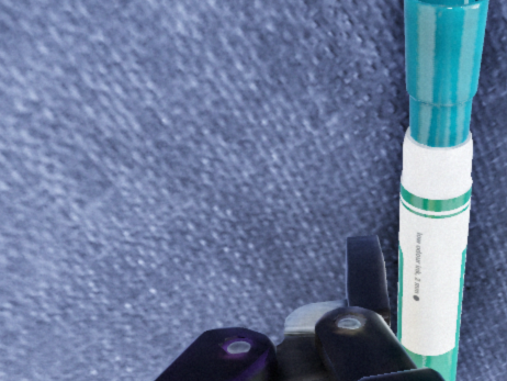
- the 3d offset from hand to the marker at <437, 211> in hand frame
Answer in cm.
- Move the gripper 0.6cm left, 1.1cm up and 0.9cm forward.
- Gripper aimed at the surface at <245, 261>, within 2cm? Reply YES or NO.
- NO
- Where does the surface at <38, 342> sit laterally compared with the fingertips in cm?
- Should be 11.7cm left.
- How far to go forward till I'm level with the surface at <38, 342> in cm?
- Looks like 3.8cm.
- What's the approach distance from the fingertips to the surface at <245, 261> in cm?
- Something like 3.2cm.
- Tell me whether the surface at <38, 342> is above or below the gripper axis in the wrist view, and how far. Answer in cm.
- A correction of 4.0cm down.
